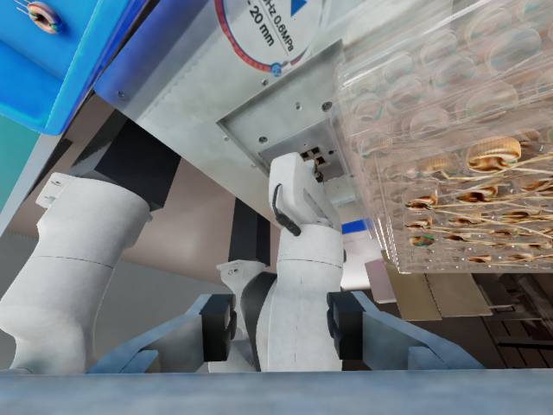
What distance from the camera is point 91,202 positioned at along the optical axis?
336 millimetres

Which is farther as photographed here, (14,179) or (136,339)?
(14,179)

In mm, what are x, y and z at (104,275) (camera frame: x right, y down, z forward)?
(-299, 118, 327)

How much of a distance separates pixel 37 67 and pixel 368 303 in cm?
40.7

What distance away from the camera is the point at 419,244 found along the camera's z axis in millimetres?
189

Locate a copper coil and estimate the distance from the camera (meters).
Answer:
(458, 239), 0.182 meters

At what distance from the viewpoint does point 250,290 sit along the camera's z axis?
307mm

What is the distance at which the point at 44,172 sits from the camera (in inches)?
40.81

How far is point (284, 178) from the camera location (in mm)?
216

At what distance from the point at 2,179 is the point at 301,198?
2.068ft

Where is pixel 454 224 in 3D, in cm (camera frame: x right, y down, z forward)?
(15.5, 1.5, 16.3)

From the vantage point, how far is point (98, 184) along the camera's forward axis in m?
0.348

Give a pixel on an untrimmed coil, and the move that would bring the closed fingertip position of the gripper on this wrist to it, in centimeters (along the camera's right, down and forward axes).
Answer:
[429, 200], offset (10.9, -5.0, 5.0)

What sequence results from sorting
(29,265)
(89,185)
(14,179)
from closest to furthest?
(29,265), (89,185), (14,179)

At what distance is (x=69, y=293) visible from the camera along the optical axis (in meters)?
0.280

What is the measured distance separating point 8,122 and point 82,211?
162mm

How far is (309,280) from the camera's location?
0.211m

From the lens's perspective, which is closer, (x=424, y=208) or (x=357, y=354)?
(x=357, y=354)

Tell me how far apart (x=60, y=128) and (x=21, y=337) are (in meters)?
0.296
